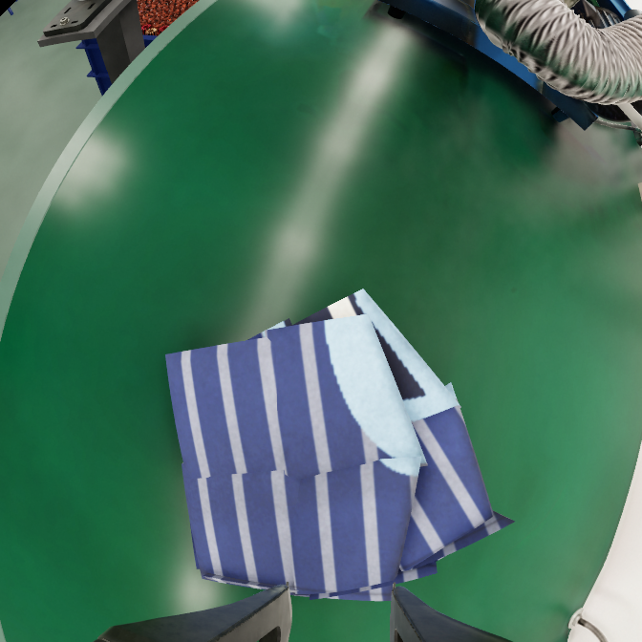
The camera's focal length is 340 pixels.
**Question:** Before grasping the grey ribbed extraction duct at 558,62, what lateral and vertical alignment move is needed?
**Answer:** Right 15.1 centimeters, up 30.4 centimeters.

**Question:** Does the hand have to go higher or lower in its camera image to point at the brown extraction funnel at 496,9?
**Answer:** Up.

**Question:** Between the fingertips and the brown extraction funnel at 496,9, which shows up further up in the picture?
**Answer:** The brown extraction funnel at 496,9.

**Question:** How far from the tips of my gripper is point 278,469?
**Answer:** About 9.4 centimeters.

